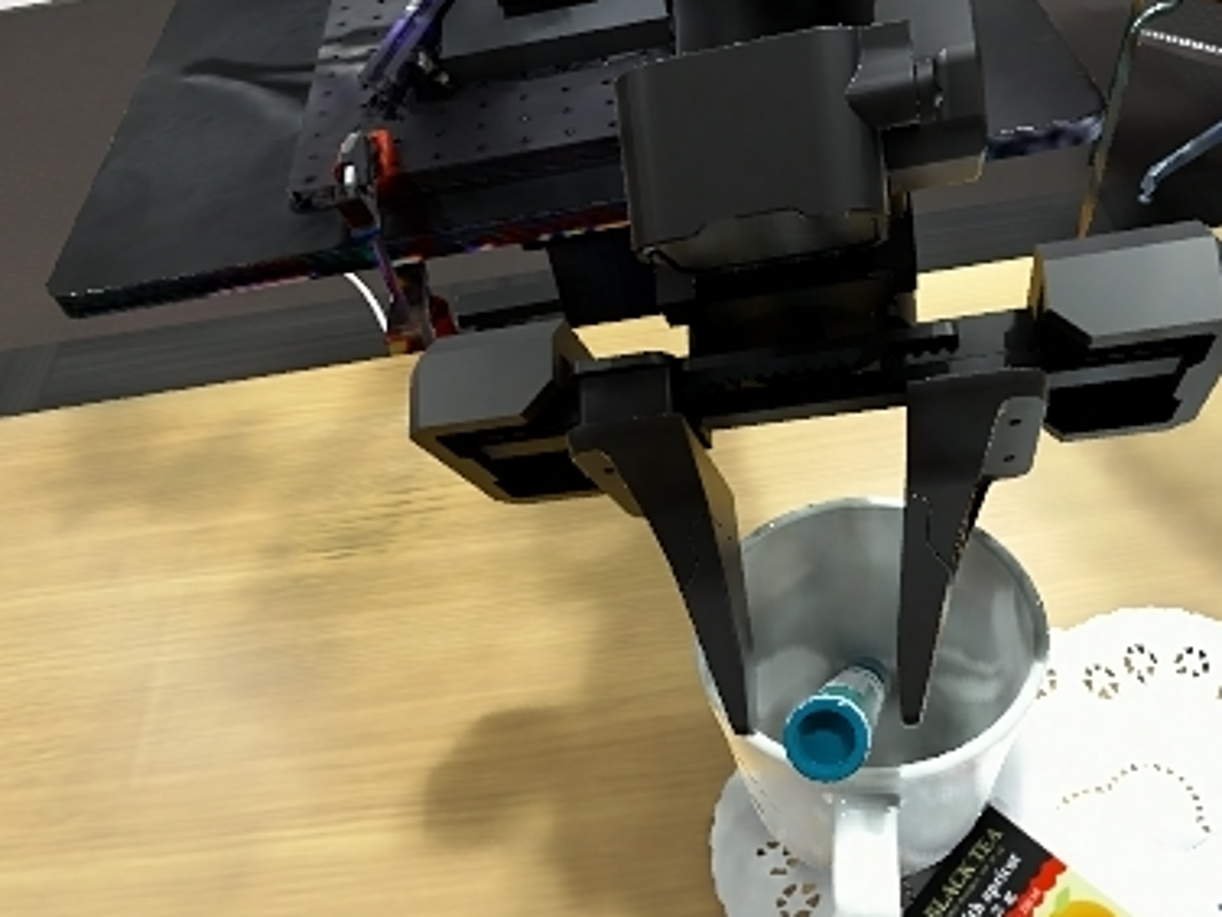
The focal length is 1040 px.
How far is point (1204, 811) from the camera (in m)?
0.330
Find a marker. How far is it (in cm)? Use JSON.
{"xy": [814, 739], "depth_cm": 23.8}
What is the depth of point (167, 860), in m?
0.366
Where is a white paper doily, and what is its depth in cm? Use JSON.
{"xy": [1077, 730], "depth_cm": 35.2}
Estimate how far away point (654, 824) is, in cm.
35.2
